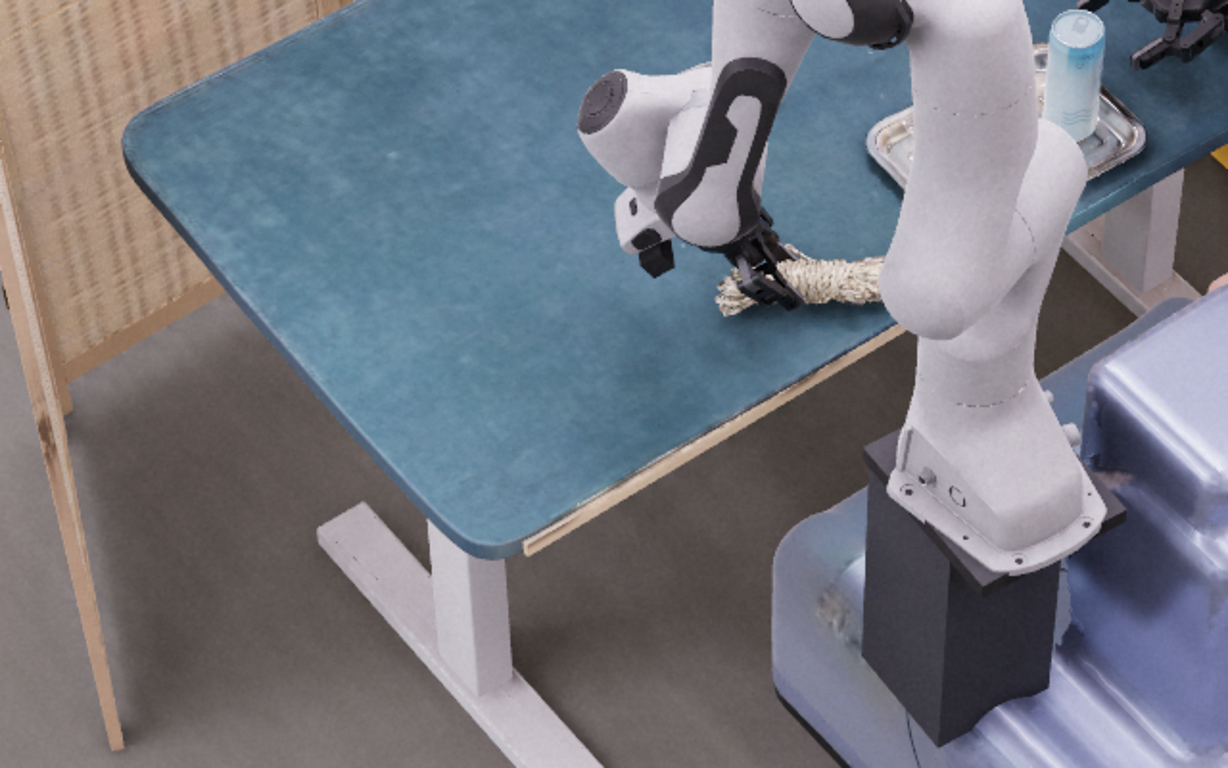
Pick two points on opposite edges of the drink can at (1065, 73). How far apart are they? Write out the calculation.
Physical size ~ 5.7 cm
Opposite edges: (1045, 72), (1101, 77)
Apparent size = sqrt((1101 - 1045)**2 + (77 - 72)**2) = 56 px
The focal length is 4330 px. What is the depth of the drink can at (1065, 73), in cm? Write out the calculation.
Depth = focal length * physical size / apparent size = 4330 * 5.7 / 56 = 440.7 cm
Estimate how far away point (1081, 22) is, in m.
4.427
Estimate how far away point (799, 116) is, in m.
4.550
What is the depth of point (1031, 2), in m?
4.648
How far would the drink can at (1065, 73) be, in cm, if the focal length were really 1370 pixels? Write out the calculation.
Depth = focal length * physical size / apparent size = 1370 * 5.7 / 56 = 139.4 cm
